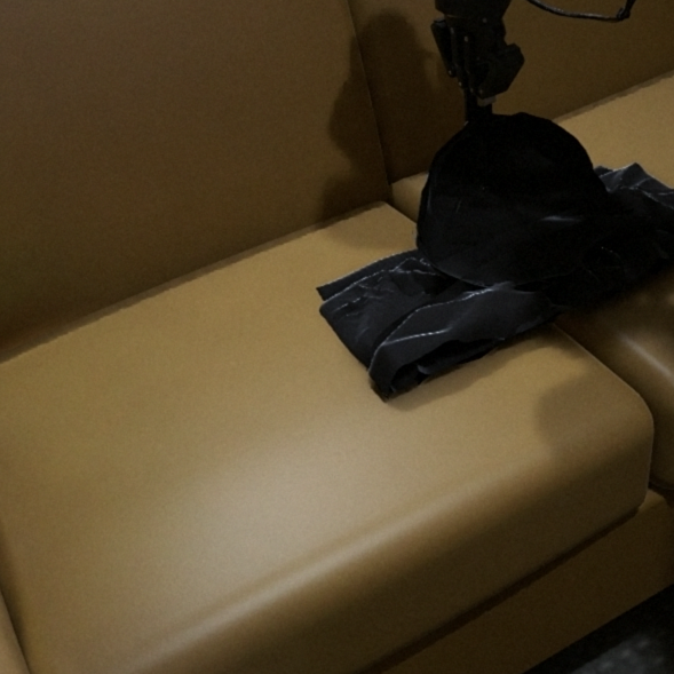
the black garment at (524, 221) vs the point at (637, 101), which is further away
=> the point at (637, 101)
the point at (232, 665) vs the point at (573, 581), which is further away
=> the point at (573, 581)
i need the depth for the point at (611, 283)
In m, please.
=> 1.08 m
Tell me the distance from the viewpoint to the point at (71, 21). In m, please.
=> 1.10 m
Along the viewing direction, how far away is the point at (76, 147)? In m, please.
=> 1.13 m
